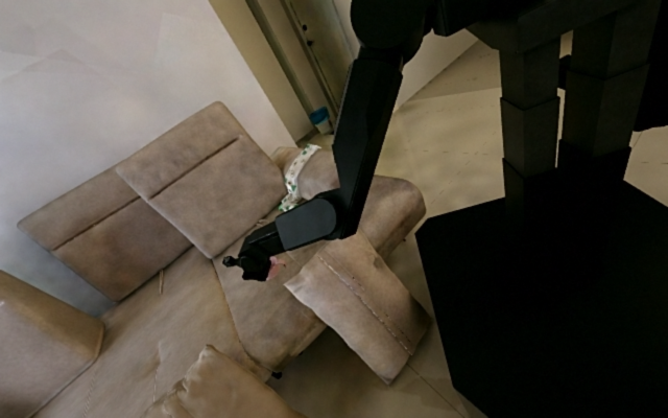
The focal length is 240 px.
lens-to-surface at (547, 202) distance	0.438 meters.
estimated depth of the surface at (664, 393)	0.396 meters.
the surface at (235, 201)/the beige pillow @ (398, 319) closer to camera	The beige pillow @ (398, 319).
farthest of the surface at (517, 294) and the surface at (97, 30)	The surface at (97, 30).
closest to lens, the surface at (480, 354) or the surface at (46, 75)	The surface at (480, 354).
point-to-point distance the surface at (97, 30)–the beige pillow @ (398, 319)	1.955 meters.
